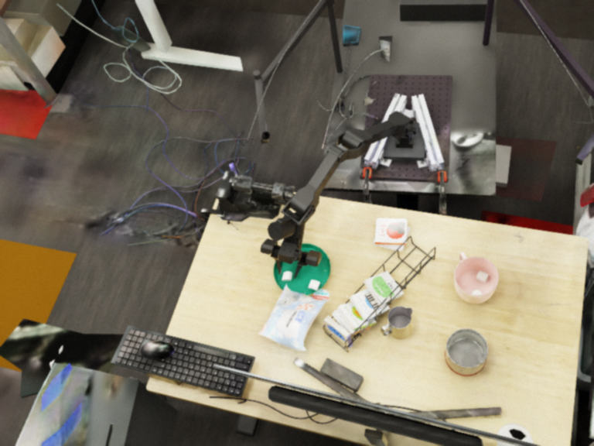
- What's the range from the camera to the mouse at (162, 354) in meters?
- about 1.99 m
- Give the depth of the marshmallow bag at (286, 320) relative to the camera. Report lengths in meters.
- about 1.99 m
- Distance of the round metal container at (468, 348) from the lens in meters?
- about 1.93 m
